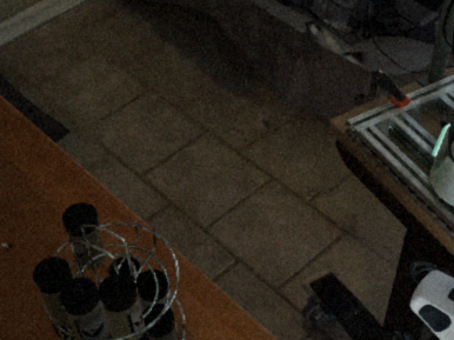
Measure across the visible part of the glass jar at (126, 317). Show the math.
Real span ≈ 4.2 cm
Opposite edges: (108, 323), (142, 313)
Apparent span = √((142 − 108)² + (323 − 313)²) = 35 px
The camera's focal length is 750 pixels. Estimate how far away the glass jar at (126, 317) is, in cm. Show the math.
Depth = focal length × real span ÷ apparent span = 750 × 4.2 ÷ 35 = 90.0 cm
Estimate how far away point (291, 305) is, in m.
2.113
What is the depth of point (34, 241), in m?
1.219
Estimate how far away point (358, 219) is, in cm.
229.2
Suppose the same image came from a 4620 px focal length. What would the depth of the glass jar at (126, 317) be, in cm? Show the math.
Depth = focal length × real span ÷ apparent span = 4620 × 4.2 ÷ 35 = 554.4 cm
